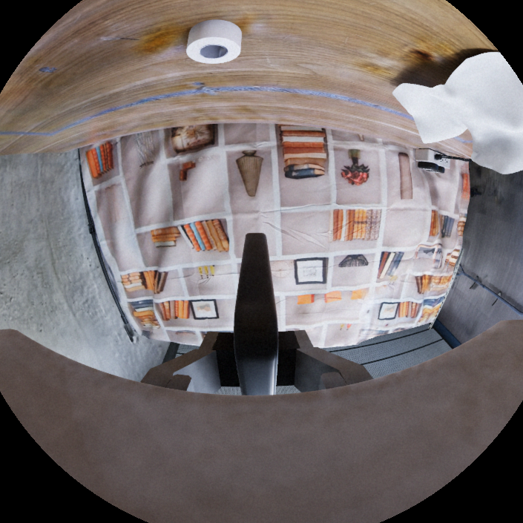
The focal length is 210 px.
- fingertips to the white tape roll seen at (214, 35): 9.0 inches
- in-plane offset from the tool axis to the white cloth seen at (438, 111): Right 9.7 inches, up 8.7 inches
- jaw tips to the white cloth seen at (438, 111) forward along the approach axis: 3.7 inches
